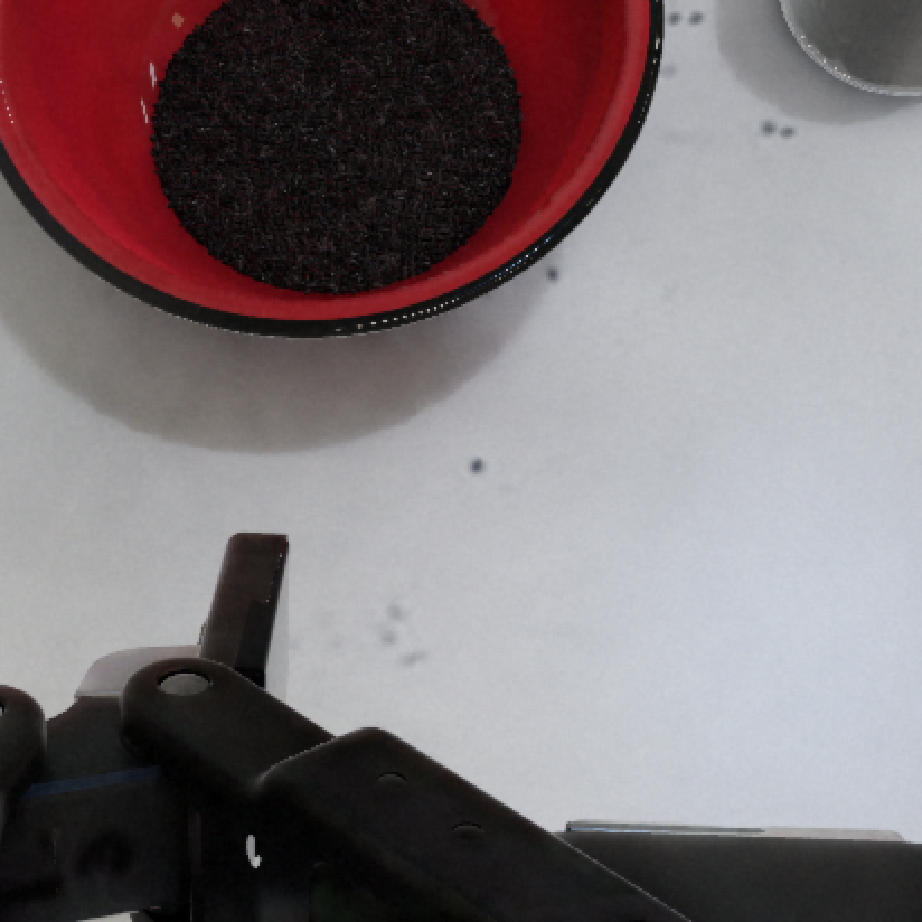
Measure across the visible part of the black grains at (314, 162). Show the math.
Physical size ~ 2.7 cm
Endpoints: (260, 158), (364, 166)
Apparent size = sqrt((364 - 260)**2 + (166 - 158)**2) = 104 px
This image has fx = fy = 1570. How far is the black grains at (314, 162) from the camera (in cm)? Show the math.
Distance = focal length * physical size / apparent size = 1570 * 2.7 / 104 = 40.8 cm
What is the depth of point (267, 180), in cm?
39.5
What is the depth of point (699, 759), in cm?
37.1
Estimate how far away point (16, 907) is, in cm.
14.4
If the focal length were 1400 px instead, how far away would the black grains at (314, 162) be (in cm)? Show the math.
Distance = focal length * physical size / apparent size = 1400 * 2.7 / 104 = 36.3 cm
